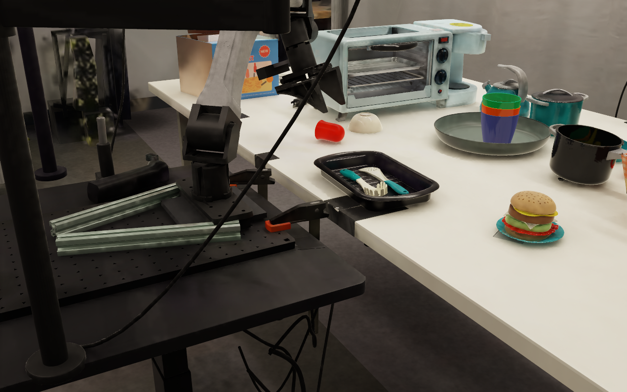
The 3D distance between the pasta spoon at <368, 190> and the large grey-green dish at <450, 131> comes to 0.45 metres.
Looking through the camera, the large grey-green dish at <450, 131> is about 1.44 metres away.
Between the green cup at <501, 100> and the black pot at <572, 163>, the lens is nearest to the black pot.
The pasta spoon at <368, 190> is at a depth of 1.07 metres.
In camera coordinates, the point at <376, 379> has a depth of 1.83 metres.
